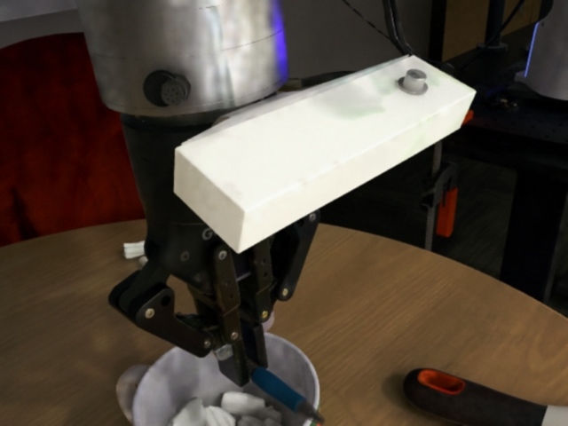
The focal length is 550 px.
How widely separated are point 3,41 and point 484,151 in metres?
1.338

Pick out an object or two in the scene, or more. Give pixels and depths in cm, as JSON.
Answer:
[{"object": "blue pen", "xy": [274, 390], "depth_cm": 32.0}]

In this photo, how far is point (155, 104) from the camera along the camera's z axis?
8.46 inches

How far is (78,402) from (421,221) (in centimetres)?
181.8

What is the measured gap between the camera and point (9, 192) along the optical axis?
77.7 centimetres

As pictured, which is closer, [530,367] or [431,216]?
[530,367]

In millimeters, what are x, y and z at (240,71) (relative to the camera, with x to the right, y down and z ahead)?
(-17, -56, 219)

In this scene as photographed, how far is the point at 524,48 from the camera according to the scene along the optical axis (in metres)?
1.109

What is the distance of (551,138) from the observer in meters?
0.682

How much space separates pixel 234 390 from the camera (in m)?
0.429

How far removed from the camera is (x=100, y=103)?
0.779 metres

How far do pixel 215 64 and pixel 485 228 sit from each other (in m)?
2.016

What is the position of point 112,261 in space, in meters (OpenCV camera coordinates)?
(-0.205, 0.058, 0.660)

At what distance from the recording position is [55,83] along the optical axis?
30.77 inches

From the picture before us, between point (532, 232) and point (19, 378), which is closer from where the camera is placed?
point (19, 378)

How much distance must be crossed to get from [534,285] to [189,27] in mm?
744

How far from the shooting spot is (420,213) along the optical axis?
2195 millimetres

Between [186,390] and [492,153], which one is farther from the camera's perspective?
[492,153]
